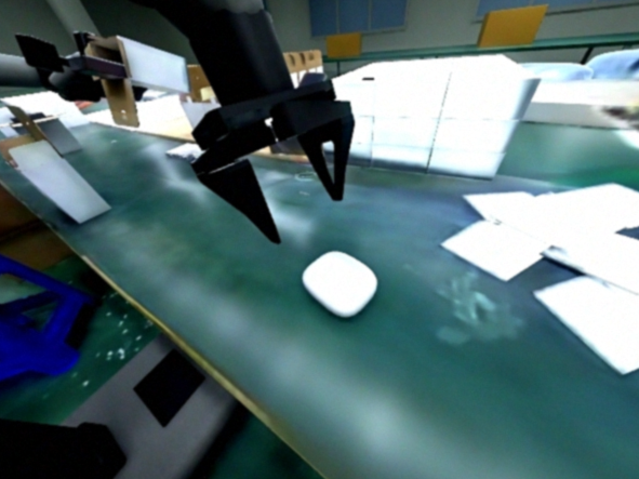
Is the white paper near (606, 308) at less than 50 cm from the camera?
Yes
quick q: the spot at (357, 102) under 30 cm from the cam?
No
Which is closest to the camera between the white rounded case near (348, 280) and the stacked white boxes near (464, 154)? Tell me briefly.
The closer one is the white rounded case.
